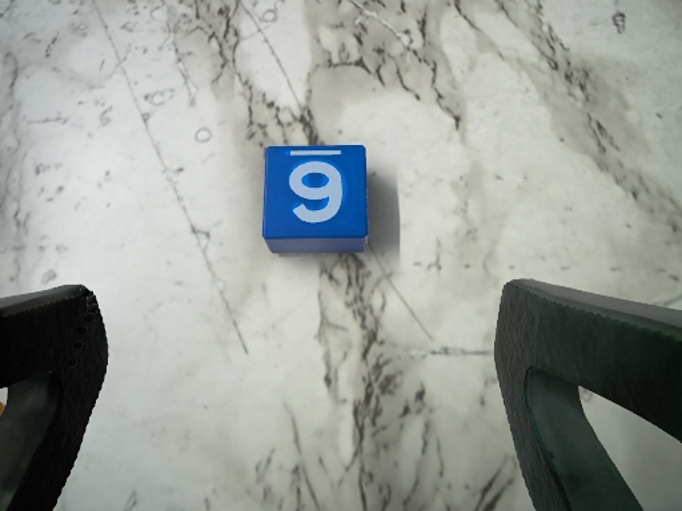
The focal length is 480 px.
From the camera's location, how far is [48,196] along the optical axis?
0.15 metres

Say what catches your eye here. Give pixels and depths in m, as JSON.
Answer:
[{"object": "dark blue block", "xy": [297, 217], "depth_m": 0.135}]

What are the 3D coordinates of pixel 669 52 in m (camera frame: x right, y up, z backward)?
(0.116, 0.072, -0.169)

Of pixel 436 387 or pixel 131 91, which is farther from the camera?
pixel 131 91

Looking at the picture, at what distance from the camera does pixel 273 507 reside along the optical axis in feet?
0.42

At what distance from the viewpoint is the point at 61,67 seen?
0.558ft

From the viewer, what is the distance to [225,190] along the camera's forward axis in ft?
0.51

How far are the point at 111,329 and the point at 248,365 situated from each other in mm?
43

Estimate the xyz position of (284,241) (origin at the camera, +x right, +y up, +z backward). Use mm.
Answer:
(-16, 4, -136)

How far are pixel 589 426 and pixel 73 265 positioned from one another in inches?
5.74

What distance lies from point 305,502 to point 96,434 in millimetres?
62

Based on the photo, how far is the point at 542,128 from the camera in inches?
6.32

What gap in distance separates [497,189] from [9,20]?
186 mm

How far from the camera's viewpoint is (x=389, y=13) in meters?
0.17

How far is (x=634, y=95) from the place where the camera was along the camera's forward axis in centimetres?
16.4

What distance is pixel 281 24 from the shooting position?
6.86 inches
